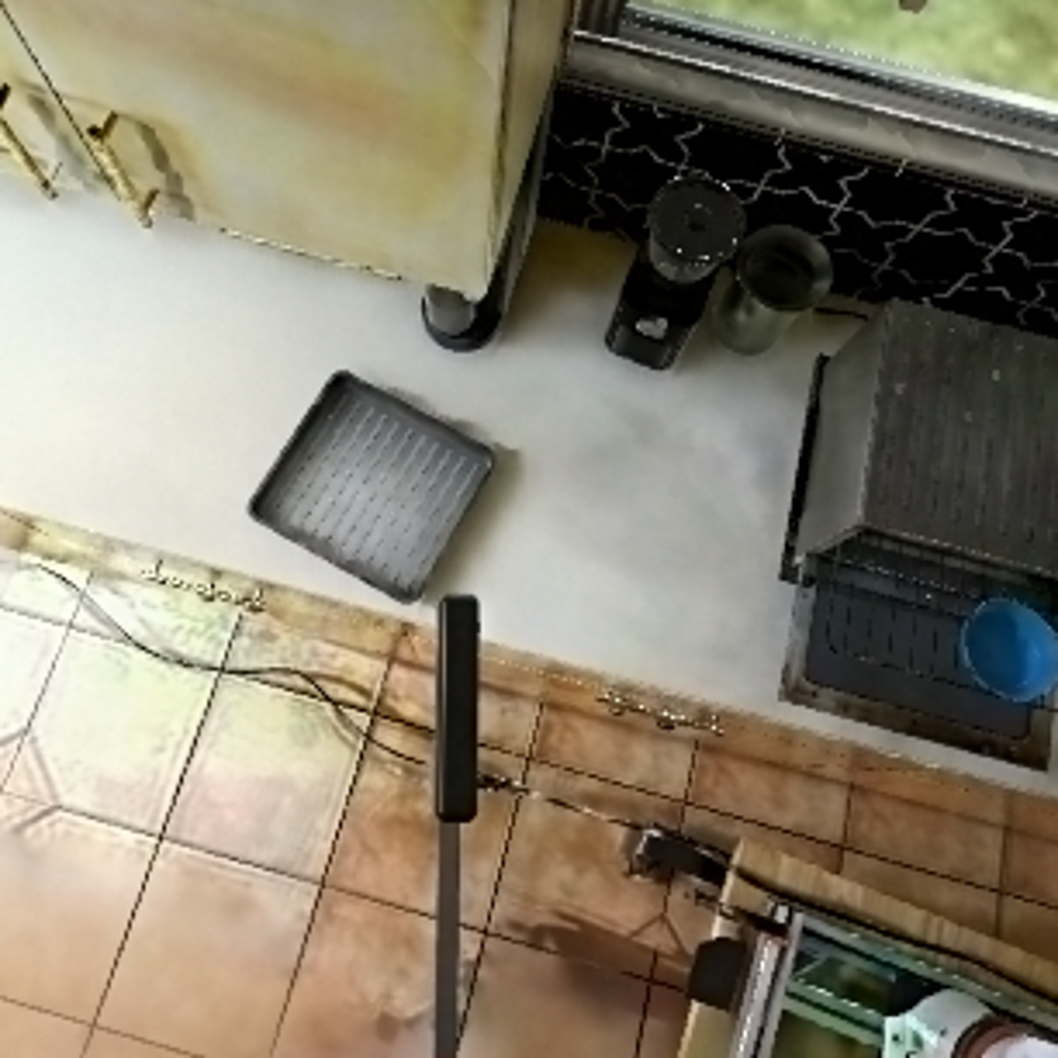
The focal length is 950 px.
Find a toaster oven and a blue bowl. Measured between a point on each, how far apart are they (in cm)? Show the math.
Toaster oven: pixel (987, 485), depth ≈ 110.9 cm
Blue bowl: pixel (1004, 651), depth ≈ 115.0 cm
Gap in the image plane ≈ 20.8 cm
Depth gap = 115.0 - 110.9 = 4.1 cm
Straight-line distance = sqrt(gap in the image plane^2 + depth gap^2) = sqrt(20.8^2 + 4.1^2) = 21.2 cm
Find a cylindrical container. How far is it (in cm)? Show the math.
Position in the image: (800, 264)
Edge pixels: (716, 333), (812, 237)
Apparent span = sqrt((812 - 716)^2 + (333 - 237)^2) = 136 px
Physical span ≈ 19.4 cm
Depth = focal length * physical span / apparent span = 950 * 19.4 / 136 = 135.5 cm
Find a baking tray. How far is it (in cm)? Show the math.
Position in the image: (385, 527)
Edge pixels: (290, 438), (457, 532)
Apparent span = sqrt((457 - 290)^2 + (532 - 438)^2) = 192 px
Physical span ≈ 26.5 cm
Depth = focal length * physical span / apparent span = 950 * 26.5 / 192 = 131.1 cm
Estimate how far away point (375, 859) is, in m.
2.03
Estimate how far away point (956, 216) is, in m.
1.22
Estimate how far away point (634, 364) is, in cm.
141.1
